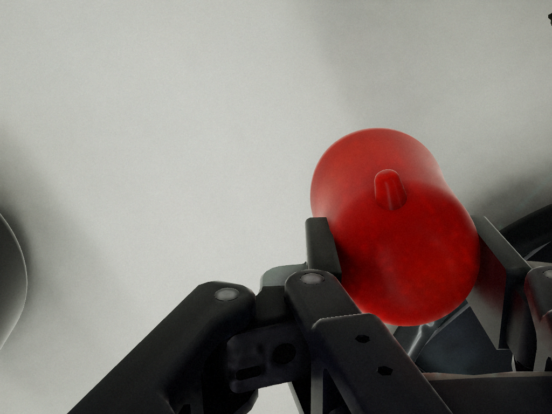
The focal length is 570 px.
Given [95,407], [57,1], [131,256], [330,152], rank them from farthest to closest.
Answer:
[131,256]
[57,1]
[330,152]
[95,407]

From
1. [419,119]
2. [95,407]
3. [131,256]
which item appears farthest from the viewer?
[131,256]

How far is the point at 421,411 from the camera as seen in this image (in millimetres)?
78

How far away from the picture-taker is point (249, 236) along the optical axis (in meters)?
0.275

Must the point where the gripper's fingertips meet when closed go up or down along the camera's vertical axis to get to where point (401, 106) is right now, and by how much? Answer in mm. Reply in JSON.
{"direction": "up", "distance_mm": 53}

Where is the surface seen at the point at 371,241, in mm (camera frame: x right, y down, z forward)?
(23, 8, 141)

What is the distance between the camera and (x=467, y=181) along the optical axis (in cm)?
26.5

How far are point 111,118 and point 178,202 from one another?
0.048 metres

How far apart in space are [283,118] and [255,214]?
4.8cm

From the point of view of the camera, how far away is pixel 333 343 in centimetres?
9.4

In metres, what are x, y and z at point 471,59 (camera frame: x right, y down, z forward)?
(0.082, -0.062, 0.242)

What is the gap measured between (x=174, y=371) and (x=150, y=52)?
17.5 cm

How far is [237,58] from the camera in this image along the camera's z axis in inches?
9.48

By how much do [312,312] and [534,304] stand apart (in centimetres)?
4.4

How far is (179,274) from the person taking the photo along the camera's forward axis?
0.927 feet

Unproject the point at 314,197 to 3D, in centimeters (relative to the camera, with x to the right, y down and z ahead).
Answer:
(1.2, -0.3, 18.5)

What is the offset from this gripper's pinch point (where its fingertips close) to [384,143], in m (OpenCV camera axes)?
(-0.001, -0.029, 0.003)

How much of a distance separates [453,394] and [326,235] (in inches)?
2.56

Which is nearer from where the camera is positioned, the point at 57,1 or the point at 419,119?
the point at 57,1

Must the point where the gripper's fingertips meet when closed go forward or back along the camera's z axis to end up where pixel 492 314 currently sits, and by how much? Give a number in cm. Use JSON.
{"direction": "back", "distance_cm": 2.9}

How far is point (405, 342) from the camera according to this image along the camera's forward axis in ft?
0.864

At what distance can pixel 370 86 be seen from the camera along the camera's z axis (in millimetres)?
246

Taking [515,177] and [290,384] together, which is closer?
[290,384]

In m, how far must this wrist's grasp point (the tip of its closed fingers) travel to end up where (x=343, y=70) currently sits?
0.100

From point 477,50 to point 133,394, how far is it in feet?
0.683

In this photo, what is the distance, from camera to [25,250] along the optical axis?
0.906 feet
